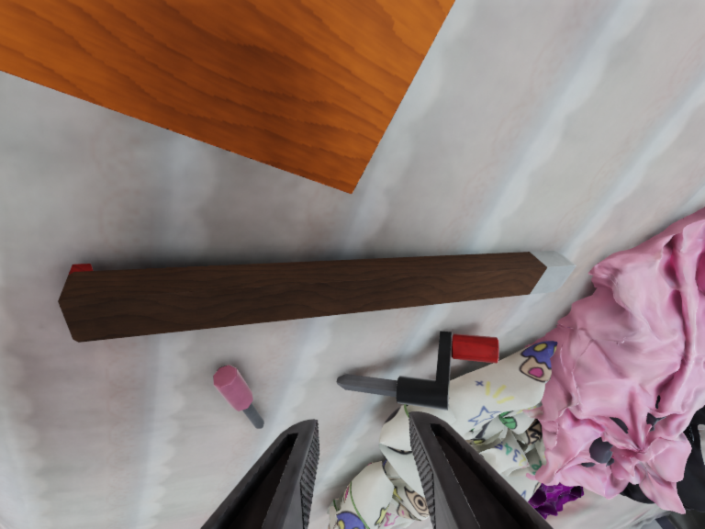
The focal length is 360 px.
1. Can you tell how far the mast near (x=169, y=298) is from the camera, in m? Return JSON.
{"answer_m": 0.135}
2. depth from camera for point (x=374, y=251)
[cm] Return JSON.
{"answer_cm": 18.4}
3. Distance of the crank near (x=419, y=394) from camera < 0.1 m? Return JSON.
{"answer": false}
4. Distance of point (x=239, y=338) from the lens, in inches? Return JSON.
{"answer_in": 7.6}
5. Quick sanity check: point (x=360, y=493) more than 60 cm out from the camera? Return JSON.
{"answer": false}
